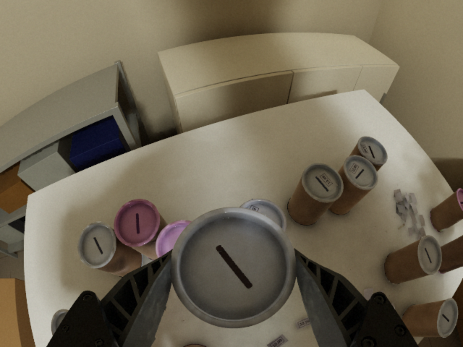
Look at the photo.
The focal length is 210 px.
- Where does the lidded tube at (304, 210) sit, left or right, with respect to the gripper?
- Right.
- Which direction along the image's vertical axis must the gripper shift to point at the brown tube at (421, 314)?
- Down.
- gripper to the brown tube at (421, 314): go left or go right?
- Right.
